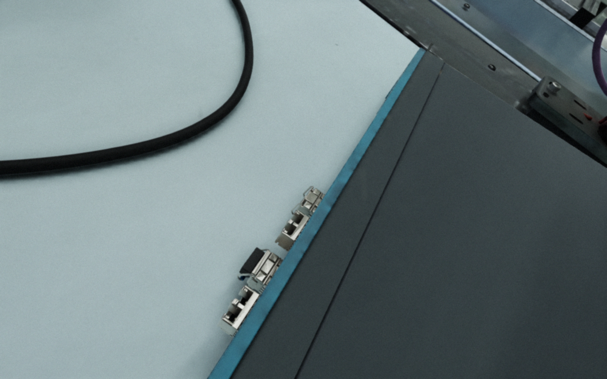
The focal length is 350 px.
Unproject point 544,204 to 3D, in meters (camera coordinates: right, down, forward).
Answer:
(0.133, 0.008, 0.190)

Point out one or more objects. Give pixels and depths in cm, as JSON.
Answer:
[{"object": "long black cable", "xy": [115, 155], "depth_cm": 15.8}]

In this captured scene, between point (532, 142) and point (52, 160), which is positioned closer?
point (52, 160)

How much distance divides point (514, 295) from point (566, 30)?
696 millimetres

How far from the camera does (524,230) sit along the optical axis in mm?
171

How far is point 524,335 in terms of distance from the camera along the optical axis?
134 mm

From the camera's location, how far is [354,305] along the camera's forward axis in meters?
0.116

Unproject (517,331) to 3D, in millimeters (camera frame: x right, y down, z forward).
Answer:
(83, 55, 134)

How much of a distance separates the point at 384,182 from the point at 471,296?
2.26 inches

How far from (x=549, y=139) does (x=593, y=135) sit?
133 mm

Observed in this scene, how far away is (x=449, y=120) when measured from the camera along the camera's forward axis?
0.205 m

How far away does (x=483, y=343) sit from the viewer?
0.410ft

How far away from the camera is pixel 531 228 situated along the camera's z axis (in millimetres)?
174

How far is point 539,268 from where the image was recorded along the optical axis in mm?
159

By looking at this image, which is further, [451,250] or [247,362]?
[451,250]

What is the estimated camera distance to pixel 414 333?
0.385 feet

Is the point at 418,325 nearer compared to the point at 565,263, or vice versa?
the point at 418,325

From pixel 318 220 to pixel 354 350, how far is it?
46mm
